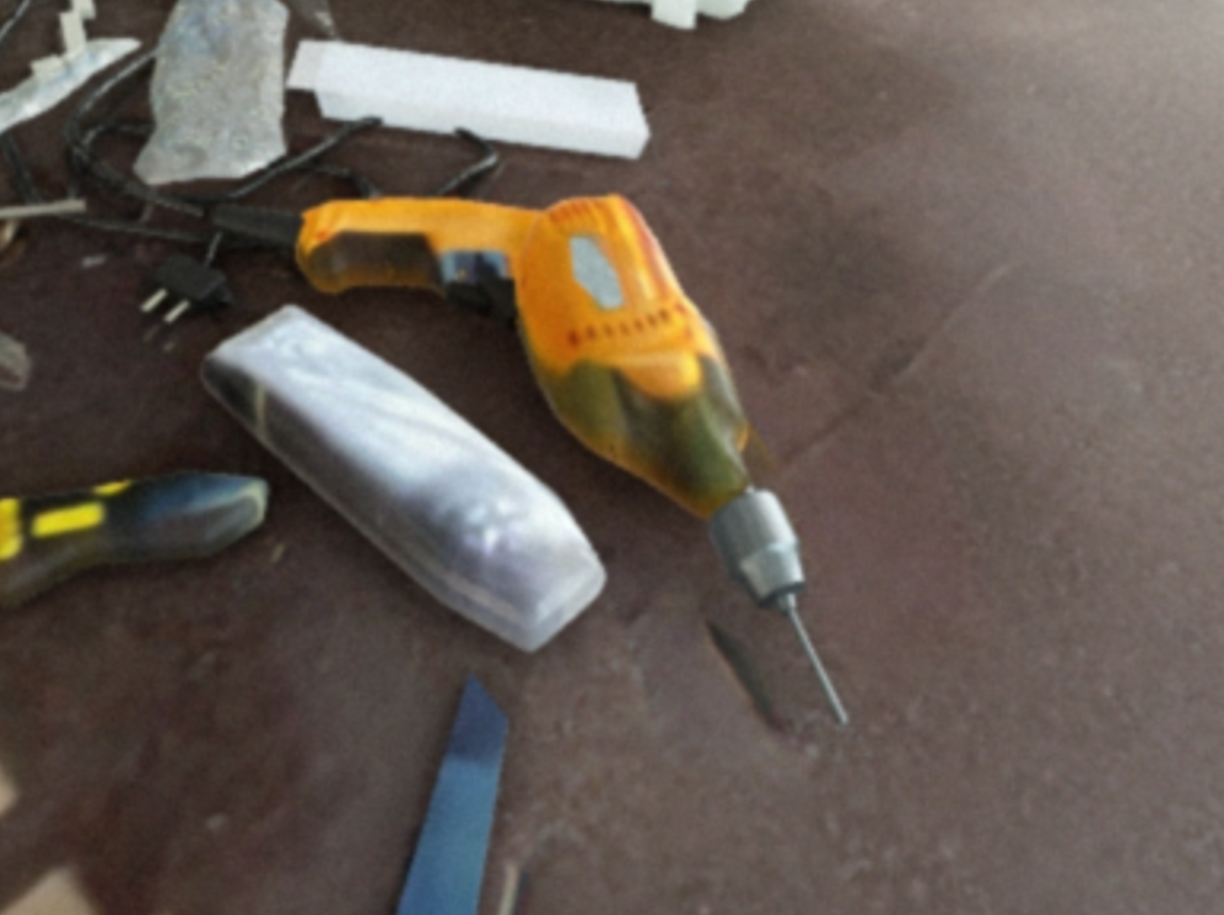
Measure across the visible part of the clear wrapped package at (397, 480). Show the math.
Physical size: about 7.4 cm
Edges: (357, 527), (457, 413)
Size in the image = sqrt((457 - 357)^2 + (527 - 413)^2) = 152 px
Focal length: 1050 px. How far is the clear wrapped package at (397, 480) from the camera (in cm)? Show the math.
Depth = focal length * physical size / size in the image = 1050 * 7.4 / 152 = 51.1 cm
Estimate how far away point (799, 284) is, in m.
0.695
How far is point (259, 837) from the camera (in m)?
0.430
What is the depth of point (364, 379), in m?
0.542
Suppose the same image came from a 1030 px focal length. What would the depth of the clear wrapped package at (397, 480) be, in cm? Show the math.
Depth = focal length * physical size / size in the image = 1030 * 7.4 / 152 = 50.1 cm
